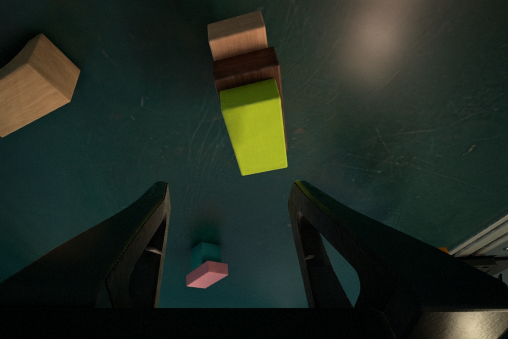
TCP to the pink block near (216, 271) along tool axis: 14.2 cm
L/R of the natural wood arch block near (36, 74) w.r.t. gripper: Left
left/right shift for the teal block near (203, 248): 1.9 cm to the left
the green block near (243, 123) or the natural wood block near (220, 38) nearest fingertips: The green block
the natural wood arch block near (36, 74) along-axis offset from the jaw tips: 5.8 cm
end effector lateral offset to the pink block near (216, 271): 0.3 cm to the left
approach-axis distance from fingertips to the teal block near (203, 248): 17.4 cm
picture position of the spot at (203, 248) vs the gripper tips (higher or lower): Lower
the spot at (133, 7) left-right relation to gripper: Left
